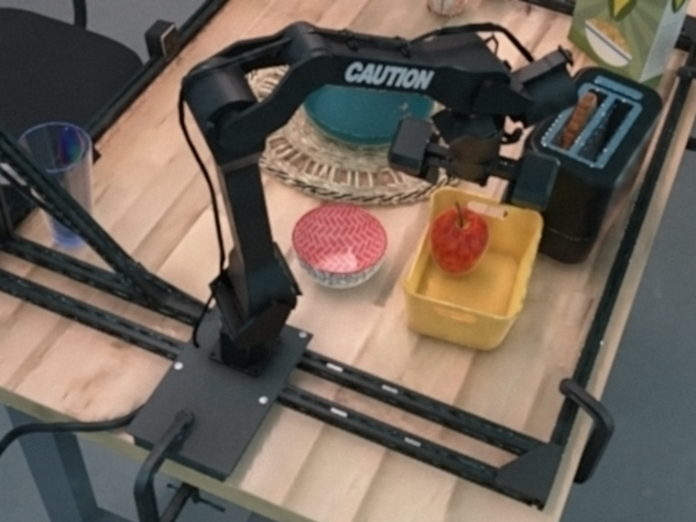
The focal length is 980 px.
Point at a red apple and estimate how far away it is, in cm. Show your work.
Pixel: (454, 241)
Opposite edges: (441, 269), (473, 210)
Apparent size = sqrt((473 - 441)**2 + (269 - 210)**2) = 67 px
Actual size ~ 8.5 cm
Distance from the camera = focal length * actual size / apparent size = 980 * 8.5 / 67 = 124.3 cm
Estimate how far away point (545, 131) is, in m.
1.216
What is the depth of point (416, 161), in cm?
108.9
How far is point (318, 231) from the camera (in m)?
1.265
